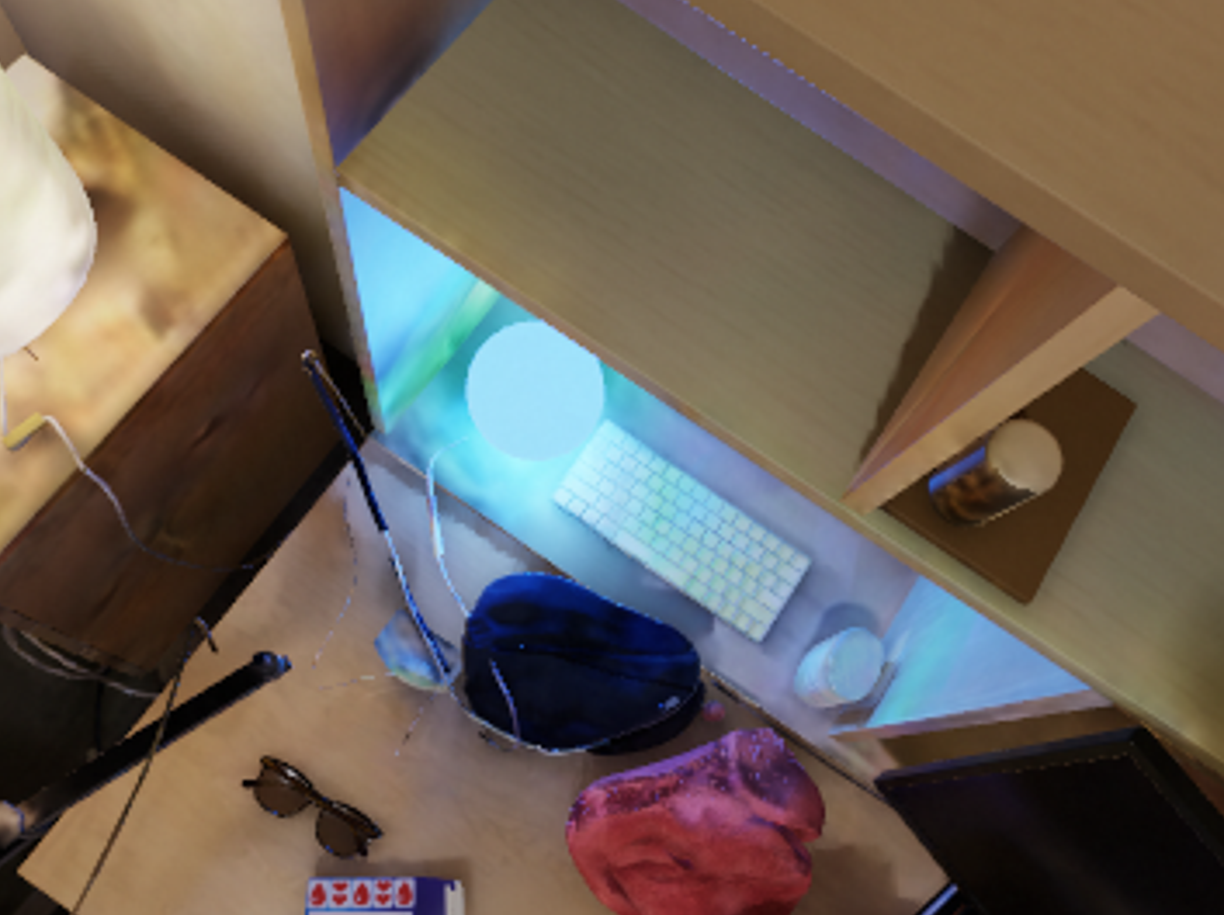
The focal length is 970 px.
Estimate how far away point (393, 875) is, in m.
0.966
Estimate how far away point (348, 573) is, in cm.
103.2
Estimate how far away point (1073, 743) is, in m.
0.641
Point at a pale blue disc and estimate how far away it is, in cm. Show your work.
Position in the image: (507, 386)
Edges: (468, 391), (603, 391)
Apparent size = 603 - 468 = 135 px
Physical size ≈ 13.7 cm
Distance = focal length * physical size / apparent size = 970 * 13.7 / 135 = 98.4 cm
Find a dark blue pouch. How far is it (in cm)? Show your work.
Position in the image: (605, 649)
Edges: (464, 625), (689, 726)
Apparent size = sqrt((689 - 464)^2 + (726 - 625)^2) = 247 px
Physical size ≈ 26.3 cm
Distance = focal length * physical size / apparent size = 970 * 26.3 / 247 = 103.3 cm
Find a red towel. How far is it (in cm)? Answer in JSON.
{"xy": [716, 868], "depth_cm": 89.6}
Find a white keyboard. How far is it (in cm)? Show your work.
Position in the image: (612, 469)
Edges: (575, 458), (786, 602)
Apparent size = sqrt((786 - 575)^2 + (602 - 458)^2) = 255 px
Physical size ≈ 28.1 cm
Distance = focal length * physical size / apparent size = 970 * 28.1 / 255 = 106.9 cm
